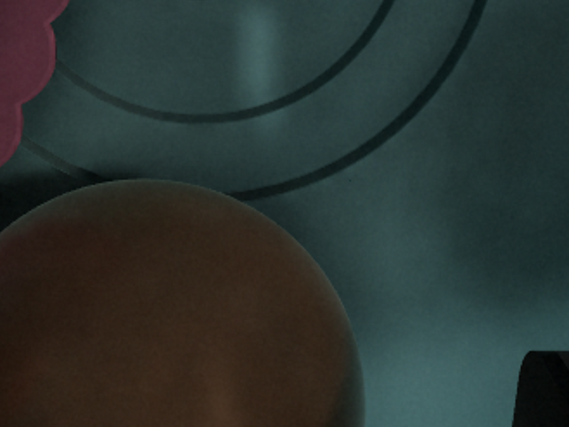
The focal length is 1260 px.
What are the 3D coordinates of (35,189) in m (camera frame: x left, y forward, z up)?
(0.027, 0.134, 0.003)

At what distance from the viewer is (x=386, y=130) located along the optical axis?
0.446ft

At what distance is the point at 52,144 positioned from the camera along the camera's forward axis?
0.440ft

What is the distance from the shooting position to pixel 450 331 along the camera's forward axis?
142 mm

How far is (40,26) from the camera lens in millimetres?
120

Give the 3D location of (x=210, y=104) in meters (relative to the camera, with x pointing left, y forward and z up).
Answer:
(0.008, 0.135, 0.012)

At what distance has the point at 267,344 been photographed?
0.11m

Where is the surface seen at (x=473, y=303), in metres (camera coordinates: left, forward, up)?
(-0.020, 0.141, -0.010)

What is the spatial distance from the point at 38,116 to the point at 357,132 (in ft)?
0.11

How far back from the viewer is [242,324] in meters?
0.11

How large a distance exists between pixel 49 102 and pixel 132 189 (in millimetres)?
19

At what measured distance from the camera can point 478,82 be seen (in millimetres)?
134

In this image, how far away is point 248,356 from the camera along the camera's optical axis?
106 mm

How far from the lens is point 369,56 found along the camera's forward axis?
134mm
